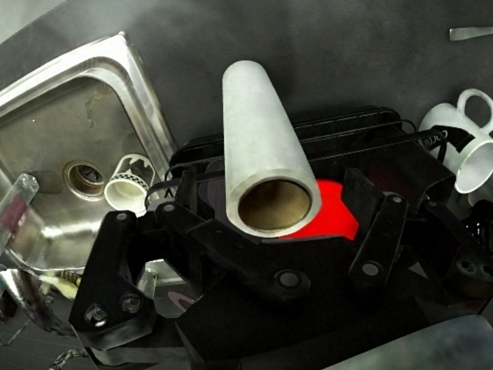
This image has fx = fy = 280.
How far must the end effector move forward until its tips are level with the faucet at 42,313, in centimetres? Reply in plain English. About 4.1 cm, forward only.
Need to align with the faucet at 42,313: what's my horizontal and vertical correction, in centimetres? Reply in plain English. Adjust 26.6 cm left and 22.8 cm down.
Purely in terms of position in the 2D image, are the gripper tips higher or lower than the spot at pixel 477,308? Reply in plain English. The gripper tips are higher in the 2D image.
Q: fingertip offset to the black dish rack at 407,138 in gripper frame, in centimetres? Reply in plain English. Move 14.0 cm right, 0.9 cm up and 5.2 cm forward.
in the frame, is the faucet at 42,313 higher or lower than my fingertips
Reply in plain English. In the frame, the faucet at 42,313 appears lower than the fingertips.
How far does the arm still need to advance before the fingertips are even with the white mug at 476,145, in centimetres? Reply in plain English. Roughly 7.5 cm ahead of the tips.
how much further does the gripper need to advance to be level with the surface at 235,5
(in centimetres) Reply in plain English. It's 15.5 cm.
